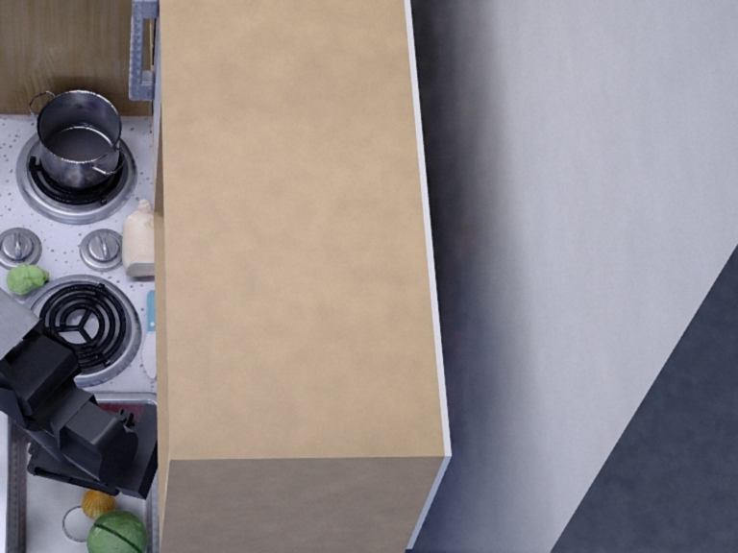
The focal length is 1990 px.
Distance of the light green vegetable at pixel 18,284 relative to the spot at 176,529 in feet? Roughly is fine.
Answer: 2 ft
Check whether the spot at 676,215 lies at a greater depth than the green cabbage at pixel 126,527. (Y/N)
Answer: N
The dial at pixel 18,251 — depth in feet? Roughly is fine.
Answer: 7 ft
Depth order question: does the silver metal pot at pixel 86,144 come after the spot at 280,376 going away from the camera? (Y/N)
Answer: Y
